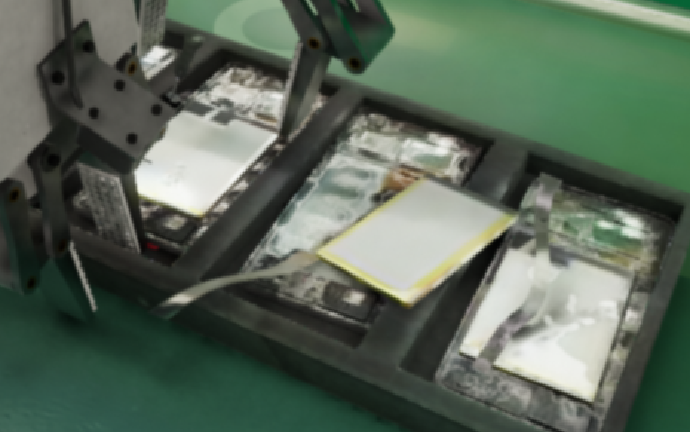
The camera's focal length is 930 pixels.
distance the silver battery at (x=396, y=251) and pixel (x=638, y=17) Approximately 33.4 cm.
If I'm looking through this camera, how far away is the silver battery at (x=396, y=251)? Roughly 43.9 cm from the viewpoint.
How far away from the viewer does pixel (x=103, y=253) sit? Maybe 42.9 cm.
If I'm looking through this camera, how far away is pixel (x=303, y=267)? Close to 43.1 cm.
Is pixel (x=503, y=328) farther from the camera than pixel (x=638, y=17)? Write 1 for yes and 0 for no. 0
